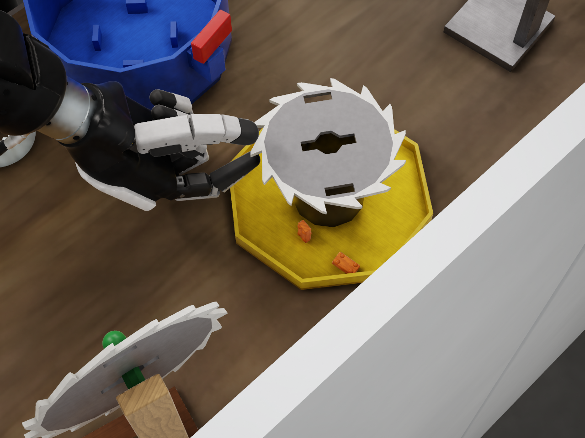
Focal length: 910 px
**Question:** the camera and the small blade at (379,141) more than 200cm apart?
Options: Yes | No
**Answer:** No

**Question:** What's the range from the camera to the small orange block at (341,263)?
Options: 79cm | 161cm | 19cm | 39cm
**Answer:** 79cm

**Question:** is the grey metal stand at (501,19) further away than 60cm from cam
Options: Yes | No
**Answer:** Yes

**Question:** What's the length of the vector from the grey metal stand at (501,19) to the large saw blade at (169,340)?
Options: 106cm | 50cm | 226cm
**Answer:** 50cm

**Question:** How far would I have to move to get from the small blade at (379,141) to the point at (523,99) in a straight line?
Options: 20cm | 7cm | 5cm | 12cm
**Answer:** 20cm

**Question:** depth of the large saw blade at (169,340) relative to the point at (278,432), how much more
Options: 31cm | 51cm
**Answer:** 31cm

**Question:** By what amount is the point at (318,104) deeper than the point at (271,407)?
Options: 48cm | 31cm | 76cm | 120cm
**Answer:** 48cm

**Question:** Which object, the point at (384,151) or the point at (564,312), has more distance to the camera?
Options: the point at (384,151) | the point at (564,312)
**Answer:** the point at (564,312)

